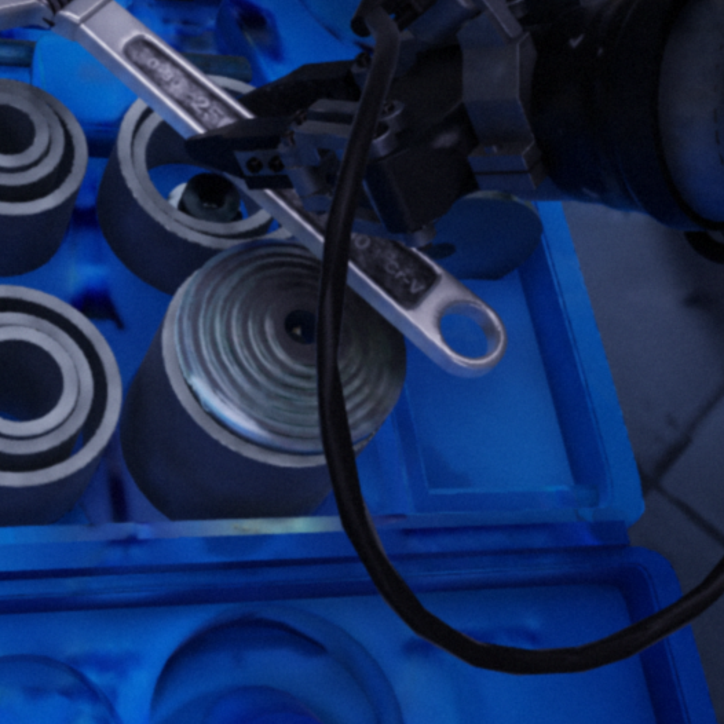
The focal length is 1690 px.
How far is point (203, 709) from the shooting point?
63.7 cm

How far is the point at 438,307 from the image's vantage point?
575 mm

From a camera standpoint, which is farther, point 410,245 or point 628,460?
point 628,460

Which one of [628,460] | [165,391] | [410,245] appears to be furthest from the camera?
[628,460]

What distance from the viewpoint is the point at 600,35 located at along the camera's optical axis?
44.7 cm

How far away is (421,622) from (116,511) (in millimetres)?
292

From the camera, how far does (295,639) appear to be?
2.176 ft

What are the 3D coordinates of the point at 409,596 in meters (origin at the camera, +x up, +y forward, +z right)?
(-0.050, 0.363, 0.010)

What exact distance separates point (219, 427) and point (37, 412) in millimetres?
83

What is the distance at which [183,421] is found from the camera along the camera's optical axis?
1.953 ft

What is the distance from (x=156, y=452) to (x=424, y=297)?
12.1 centimetres

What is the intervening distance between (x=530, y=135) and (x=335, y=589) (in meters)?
0.237

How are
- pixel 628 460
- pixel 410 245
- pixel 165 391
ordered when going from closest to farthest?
pixel 410 245 → pixel 165 391 → pixel 628 460

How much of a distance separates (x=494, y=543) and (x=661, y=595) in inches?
2.91

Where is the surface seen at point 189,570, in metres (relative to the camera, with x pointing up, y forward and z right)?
(-0.076, 0.613, -0.063)

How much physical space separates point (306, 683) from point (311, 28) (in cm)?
29.3

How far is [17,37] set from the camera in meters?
0.725

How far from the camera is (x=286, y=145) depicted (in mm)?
517

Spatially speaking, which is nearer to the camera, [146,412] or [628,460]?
[146,412]

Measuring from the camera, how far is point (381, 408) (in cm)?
60.7

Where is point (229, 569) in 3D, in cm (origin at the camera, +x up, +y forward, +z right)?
(-7.6, 61.9, -4.9)

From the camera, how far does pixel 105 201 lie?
2.260ft
